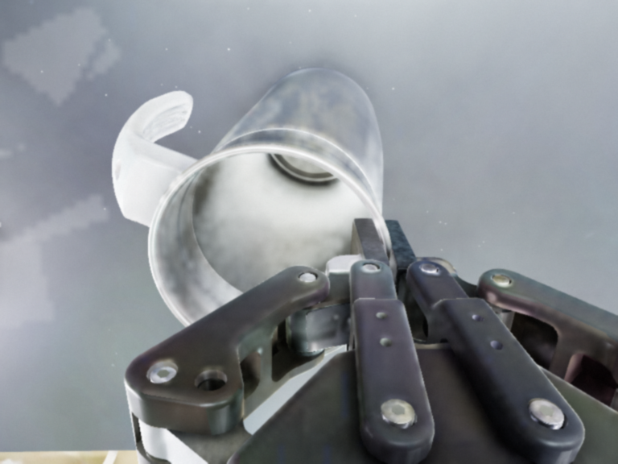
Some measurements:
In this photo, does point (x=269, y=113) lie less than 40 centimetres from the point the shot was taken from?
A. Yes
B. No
A. Yes
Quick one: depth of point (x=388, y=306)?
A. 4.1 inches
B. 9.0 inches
A. 4.1 inches
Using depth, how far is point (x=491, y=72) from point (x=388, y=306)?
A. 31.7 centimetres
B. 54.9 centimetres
A. 31.7 centimetres
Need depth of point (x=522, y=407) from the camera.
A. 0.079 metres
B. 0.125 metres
A. 0.079 metres
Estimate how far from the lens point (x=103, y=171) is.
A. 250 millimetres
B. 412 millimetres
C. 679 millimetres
B. 412 millimetres
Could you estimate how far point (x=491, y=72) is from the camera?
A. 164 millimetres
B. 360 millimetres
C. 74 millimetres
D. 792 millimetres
B. 360 millimetres
